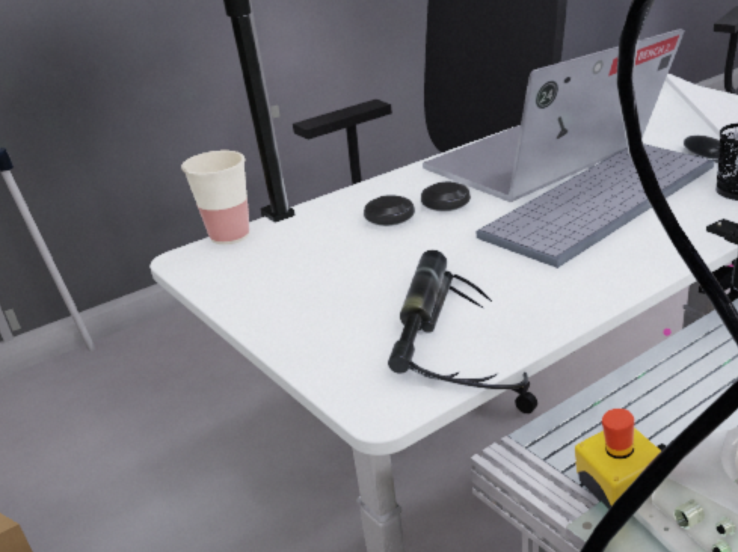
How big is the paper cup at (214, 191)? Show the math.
Real span ≈ 14.2 cm
Edges: (211, 150), (219, 244)
Span in the image = √((219 - 211)² + (244 - 150)²) = 94 px
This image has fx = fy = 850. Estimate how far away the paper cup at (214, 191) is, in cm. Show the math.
Depth = focal length × real span / span in the image = 850 × 14.2 / 94 = 128.4 cm
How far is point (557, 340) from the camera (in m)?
1.031
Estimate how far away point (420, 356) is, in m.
1.017
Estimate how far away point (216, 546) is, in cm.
190.3
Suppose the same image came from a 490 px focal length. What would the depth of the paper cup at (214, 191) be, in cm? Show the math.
Depth = focal length × real span / span in the image = 490 × 14.2 / 94 = 74.0 cm
